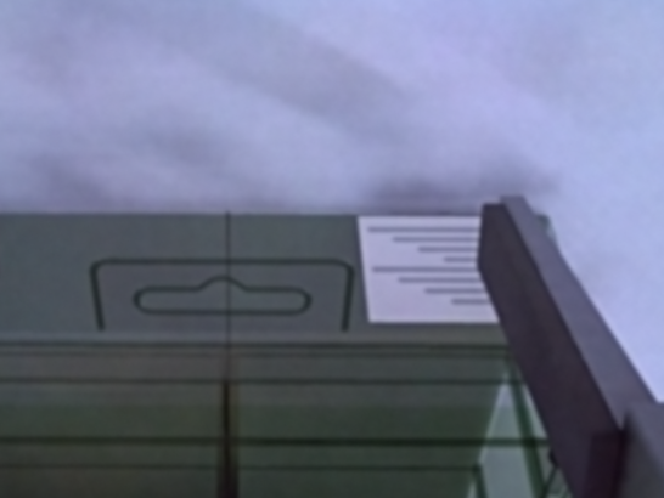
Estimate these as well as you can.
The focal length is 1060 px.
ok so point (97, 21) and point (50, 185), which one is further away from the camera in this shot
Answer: Point (50, 185)
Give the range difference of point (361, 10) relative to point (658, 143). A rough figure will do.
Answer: -3 centimeters
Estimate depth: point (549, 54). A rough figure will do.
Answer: 18 centimeters
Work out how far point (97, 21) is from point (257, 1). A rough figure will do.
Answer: 3 centimeters
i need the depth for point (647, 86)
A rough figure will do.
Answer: 19 centimeters
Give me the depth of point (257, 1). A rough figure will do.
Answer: 17 centimeters
